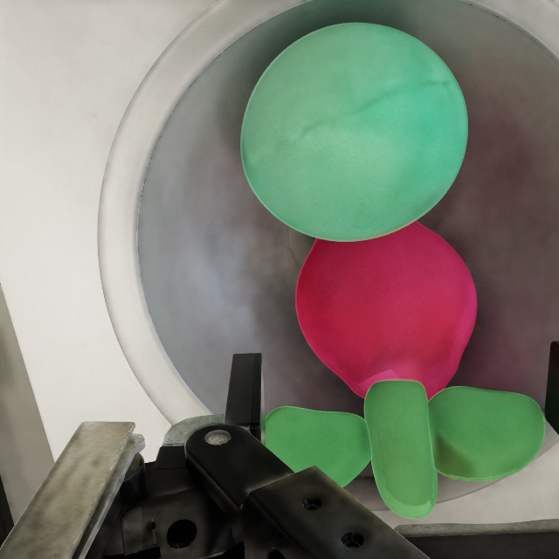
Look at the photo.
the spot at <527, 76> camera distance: 20 cm
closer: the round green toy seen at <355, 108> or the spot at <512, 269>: The round green toy seen at <355, 108>
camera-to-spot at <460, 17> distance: 19 cm
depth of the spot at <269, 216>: 25 cm
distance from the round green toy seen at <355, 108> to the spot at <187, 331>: 9 cm
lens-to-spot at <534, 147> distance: 22 cm
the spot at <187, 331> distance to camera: 22 cm
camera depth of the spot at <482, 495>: 20 cm
